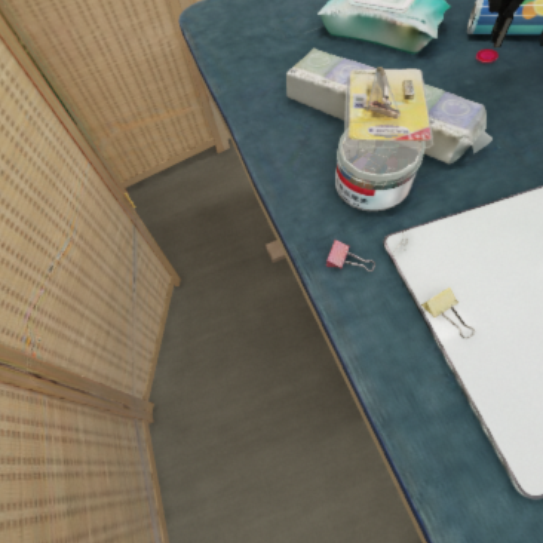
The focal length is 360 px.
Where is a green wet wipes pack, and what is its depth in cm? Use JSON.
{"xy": [396, 3], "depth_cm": 56.8}
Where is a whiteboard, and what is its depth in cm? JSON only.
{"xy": [509, 251], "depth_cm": 42.0}
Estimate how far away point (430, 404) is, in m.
0.372
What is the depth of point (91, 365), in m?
0.845
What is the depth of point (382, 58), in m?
0.601
